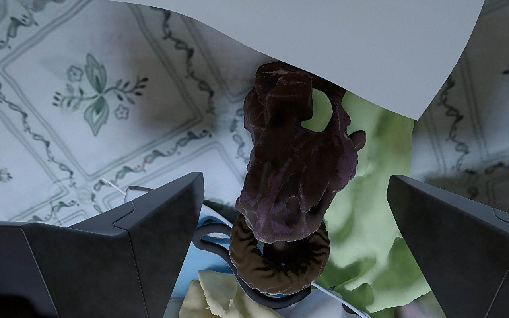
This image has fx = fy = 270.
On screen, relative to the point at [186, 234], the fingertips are higher.
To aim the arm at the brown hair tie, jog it 0.9 centimeters to the right and 5.1 centimeters down.
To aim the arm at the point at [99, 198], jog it 11.3 centimeters to the left and 3.4 centimeters down.
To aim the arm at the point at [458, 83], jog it 7.5 centimeters to the right and 3.6 centimeters up.
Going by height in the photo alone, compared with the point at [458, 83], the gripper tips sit lower.
